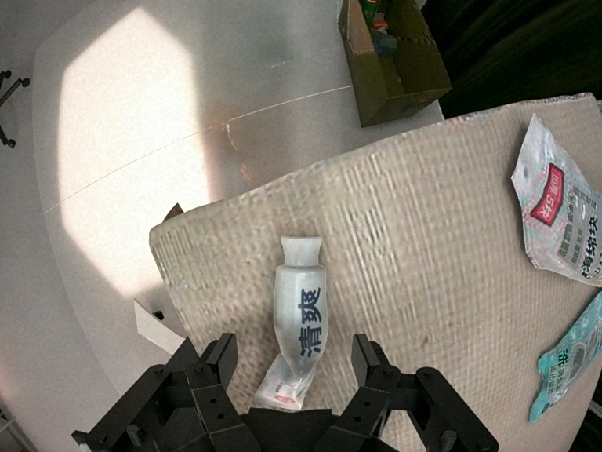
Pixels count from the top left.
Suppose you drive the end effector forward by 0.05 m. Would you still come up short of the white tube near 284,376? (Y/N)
N

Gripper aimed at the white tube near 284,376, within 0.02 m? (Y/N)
N

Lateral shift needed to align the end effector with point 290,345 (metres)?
0.003 m to the left

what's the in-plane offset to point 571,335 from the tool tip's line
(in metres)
0.370 m to the right; 0.080 m down

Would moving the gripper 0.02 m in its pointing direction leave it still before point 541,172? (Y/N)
Y

